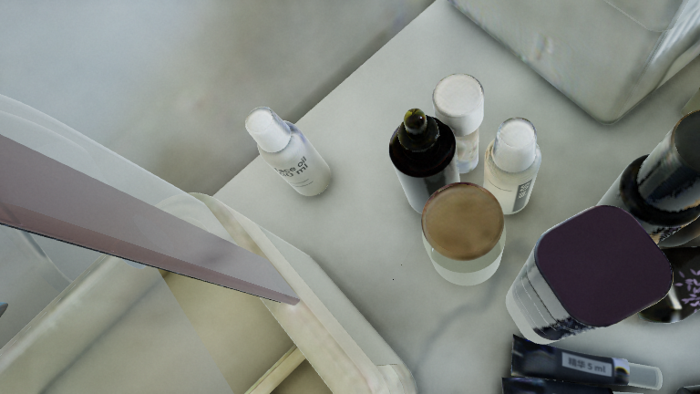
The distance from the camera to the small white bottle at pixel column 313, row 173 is thirty-six centimetres.
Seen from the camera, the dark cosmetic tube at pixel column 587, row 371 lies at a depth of twenty-nine centimetres.
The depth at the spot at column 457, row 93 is twenty-eight centimetres.
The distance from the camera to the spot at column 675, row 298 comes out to twenty-nine centimetres.
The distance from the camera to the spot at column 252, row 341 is twenty-five centimetres.
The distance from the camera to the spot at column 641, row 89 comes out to thirty-two centimetres.
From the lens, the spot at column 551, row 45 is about thirty-four centimetres away.
